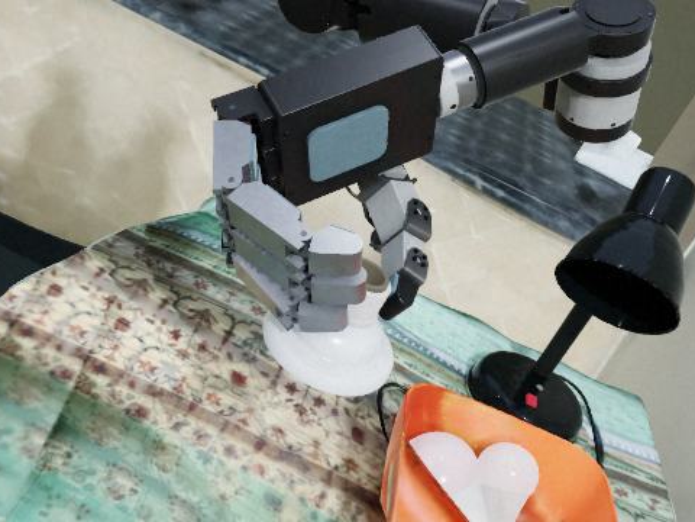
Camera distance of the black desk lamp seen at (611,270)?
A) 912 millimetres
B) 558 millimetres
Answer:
A
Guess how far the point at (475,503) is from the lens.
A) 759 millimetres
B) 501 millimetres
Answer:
A
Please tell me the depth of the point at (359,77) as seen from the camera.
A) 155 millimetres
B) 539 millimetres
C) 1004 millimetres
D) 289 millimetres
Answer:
B
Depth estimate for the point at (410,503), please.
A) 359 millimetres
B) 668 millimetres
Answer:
B
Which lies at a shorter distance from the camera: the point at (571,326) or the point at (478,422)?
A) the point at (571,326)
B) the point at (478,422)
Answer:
B
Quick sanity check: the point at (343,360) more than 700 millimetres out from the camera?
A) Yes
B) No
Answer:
B
